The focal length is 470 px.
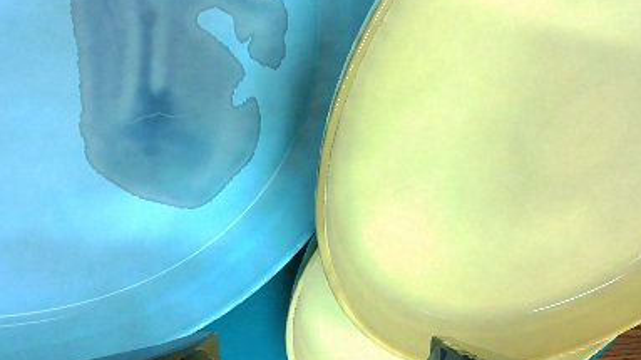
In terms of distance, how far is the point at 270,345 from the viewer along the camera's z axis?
0.672 ft

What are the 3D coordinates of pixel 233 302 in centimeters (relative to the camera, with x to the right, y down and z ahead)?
(-2.8, 3.9, 15.0)

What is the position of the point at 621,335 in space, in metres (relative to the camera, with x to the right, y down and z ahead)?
(0.193, 0.100, 0.291)

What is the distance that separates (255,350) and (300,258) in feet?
0.18

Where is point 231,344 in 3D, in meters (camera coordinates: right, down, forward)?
(-0.038, 0.070, 0.198)

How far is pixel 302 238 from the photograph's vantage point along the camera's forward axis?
14.7cm

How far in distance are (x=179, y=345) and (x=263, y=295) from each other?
0.13 meters

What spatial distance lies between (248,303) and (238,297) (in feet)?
0.13

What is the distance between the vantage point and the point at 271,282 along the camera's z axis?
0.605 ft

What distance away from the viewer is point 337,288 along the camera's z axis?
0.419ft

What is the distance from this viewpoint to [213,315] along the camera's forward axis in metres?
0.15

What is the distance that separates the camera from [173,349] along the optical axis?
5.8 centimetres

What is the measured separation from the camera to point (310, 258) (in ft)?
0.50

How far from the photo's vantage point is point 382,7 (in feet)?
0.29

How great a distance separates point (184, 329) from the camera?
5.87 inches
